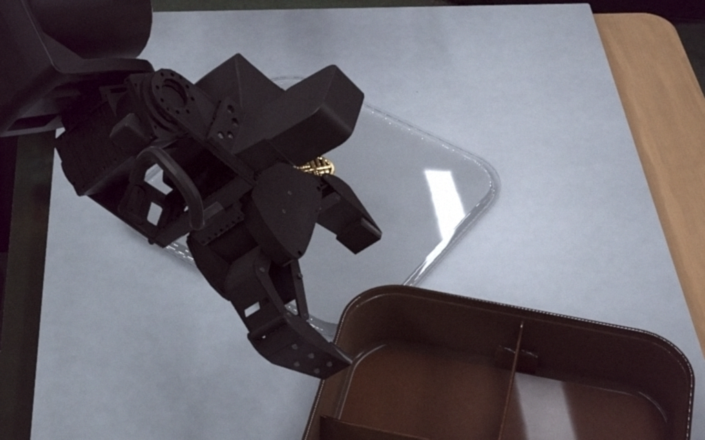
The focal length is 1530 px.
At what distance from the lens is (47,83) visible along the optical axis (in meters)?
0.889

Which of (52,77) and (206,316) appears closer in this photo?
(52,77)

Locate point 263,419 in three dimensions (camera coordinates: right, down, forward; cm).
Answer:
(-6.6, 14.8, 112.8)

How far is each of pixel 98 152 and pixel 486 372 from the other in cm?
37.5

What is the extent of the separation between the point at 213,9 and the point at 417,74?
3.631ft

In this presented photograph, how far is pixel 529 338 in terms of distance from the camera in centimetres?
114.1

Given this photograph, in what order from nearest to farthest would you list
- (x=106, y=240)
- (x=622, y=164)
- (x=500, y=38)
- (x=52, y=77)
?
(x=52, y=77) < (x=106, y=240) < (x=622, y=164) < (x=500, y=38)

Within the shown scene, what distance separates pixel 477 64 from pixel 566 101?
9.5 cm

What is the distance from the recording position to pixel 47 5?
35.69 inches

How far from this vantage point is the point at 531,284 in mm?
1237

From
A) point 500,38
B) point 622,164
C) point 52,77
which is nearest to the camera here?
point 52,77

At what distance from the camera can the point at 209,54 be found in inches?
56.67

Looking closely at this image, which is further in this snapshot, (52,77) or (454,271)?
(454,271)

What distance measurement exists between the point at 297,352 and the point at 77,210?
1.261 ft

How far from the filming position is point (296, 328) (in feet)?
3.119

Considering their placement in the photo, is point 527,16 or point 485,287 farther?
point 527,16

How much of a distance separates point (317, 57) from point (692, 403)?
21.31 inches

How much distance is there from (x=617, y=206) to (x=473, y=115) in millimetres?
165

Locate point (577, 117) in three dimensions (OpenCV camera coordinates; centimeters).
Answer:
(20.5, -9.3, 139.1)

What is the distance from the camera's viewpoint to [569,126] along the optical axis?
138.1 centimetres

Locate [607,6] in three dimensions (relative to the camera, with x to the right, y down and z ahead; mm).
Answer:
(413, -346, 2474)

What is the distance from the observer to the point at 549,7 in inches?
59.52

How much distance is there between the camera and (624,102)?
143.8 cm
